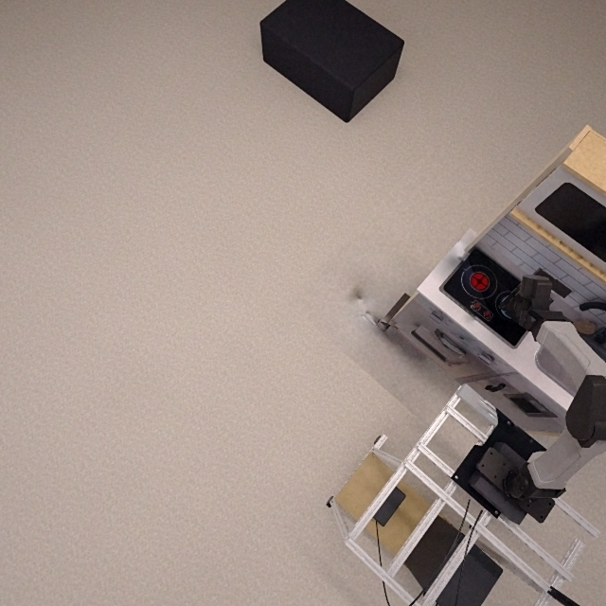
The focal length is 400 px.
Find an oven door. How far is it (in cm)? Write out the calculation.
Location: (414, 324)
Edges: (400, 311), (476, 373)
Apparent size = √((476 − 400)² + (373 − 311)²) = 98 px
Real size ≈ 33.1 cm
Distance from the camera = focal length × real size ÷ apparent size = 400 × 33.1 ÷ 98 = 135.1 cm
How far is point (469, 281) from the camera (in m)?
1.209
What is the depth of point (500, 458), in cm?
103.7
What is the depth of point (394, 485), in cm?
110.1
